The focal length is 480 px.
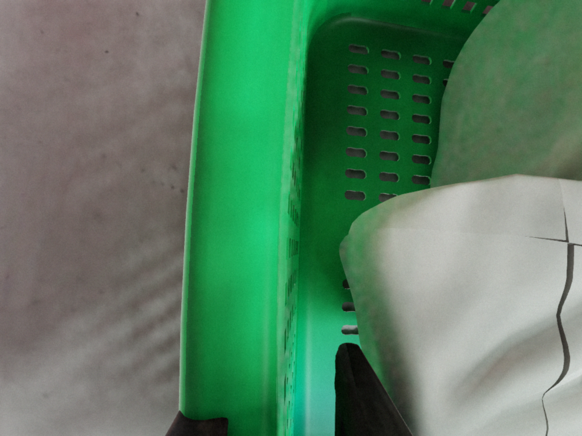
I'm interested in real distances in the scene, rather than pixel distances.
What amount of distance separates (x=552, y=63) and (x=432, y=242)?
0.268 feet

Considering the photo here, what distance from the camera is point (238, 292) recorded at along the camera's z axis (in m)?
0.082

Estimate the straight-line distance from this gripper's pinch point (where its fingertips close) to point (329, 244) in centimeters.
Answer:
9.2

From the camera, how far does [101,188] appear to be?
17.6 centimetres

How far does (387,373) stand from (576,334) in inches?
1.55

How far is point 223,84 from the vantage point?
0.280 ft

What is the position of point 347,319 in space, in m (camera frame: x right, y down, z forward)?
(0.023, 0.040, 0.192)

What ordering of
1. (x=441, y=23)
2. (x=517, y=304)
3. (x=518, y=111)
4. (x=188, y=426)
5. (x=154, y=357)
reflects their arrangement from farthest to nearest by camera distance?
1. (x=441, y=23)
2. (x=154, y=357)
3. (x=518, y=111)
4. (x=517, y=304)
5. (x=188, y=426)

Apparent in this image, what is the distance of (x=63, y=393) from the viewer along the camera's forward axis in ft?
0.543

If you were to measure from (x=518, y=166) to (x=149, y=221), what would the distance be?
128 mm

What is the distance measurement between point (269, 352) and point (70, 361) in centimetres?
11.5

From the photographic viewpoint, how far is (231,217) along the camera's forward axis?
8.3 cm

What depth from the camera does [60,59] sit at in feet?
0.580

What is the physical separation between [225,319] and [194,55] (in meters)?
0.139

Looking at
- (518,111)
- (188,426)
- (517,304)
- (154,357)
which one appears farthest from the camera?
(154,357)

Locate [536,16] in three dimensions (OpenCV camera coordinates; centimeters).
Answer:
(7.8, -6.4, 15.2)

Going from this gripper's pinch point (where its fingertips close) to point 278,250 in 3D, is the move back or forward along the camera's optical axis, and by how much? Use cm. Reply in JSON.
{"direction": "back", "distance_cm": 1.8}

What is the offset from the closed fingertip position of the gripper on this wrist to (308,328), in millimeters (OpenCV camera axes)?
(8, 11, 82)

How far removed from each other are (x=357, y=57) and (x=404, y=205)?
0.403ft

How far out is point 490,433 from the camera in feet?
0.324

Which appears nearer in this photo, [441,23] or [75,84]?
[75,84]

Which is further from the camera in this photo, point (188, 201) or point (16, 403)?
point (16, 403)

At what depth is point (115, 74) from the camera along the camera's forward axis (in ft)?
0.595

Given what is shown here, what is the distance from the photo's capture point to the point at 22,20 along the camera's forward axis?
175 millimetres

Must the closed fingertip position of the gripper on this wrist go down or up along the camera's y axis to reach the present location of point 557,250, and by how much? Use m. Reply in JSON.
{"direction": "up", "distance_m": 0.026}

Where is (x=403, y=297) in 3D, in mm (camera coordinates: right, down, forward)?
(23, 16, 97)

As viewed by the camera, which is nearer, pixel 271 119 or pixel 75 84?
pixel 271 119
